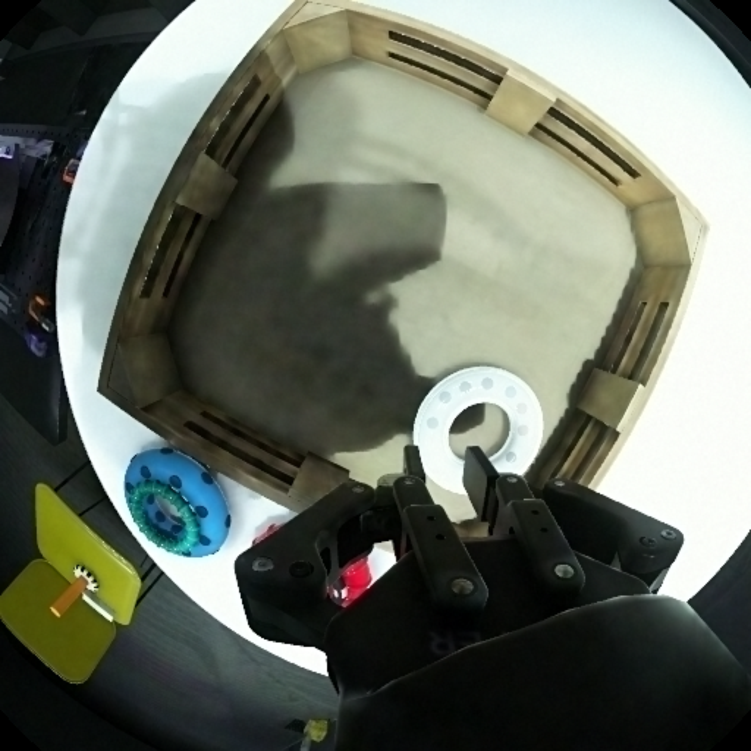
Query: Work out how far left or right the teal green ring at (181, 543) is from the claw.
Result: 178mm left
Query: What does the arm have to do, in the gripper's frame, to bring its fingertips to the blue ring at (203, 495)?
Result: 153mm left, then 48mm down, then 32mm forward
Query: Tell me how far into the scene the point at (301, 357) sits, measured from the camera.
Result: ~211mm
Query: Tool tip moves 70mm along its heading. Still short of the white ring at (442, 408) afterwards?
Result: no
Query: Should the jaws be shifted right to match up with the point at (301, 357)?
Result: no
Query: How far does the TCP still need to travel forward to reach the level of the teal green ring at (181, 543)?
Result: ~22mm
